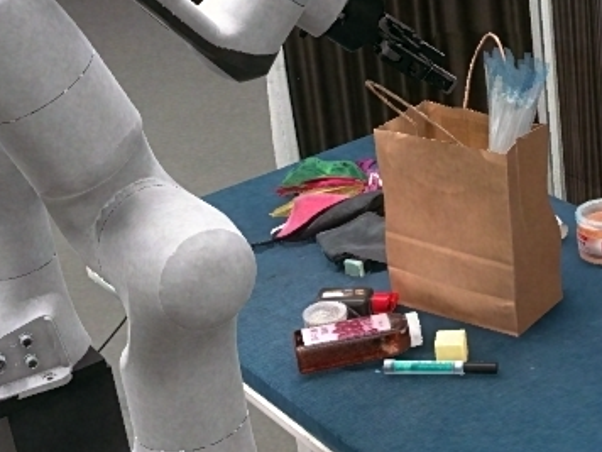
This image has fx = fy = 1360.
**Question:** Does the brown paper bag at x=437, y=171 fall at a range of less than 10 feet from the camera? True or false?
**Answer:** true

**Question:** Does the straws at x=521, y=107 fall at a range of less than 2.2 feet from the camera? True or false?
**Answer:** false

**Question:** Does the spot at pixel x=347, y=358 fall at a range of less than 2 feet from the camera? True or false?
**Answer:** false

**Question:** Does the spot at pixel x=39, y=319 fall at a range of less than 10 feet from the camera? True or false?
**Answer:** true

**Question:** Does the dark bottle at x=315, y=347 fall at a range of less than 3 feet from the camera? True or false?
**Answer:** false

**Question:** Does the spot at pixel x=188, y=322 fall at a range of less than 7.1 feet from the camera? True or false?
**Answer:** true

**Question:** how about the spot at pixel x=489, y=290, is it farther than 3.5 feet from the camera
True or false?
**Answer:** true

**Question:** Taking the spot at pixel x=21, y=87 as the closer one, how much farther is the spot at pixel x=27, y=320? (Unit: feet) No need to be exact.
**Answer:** 2 feet

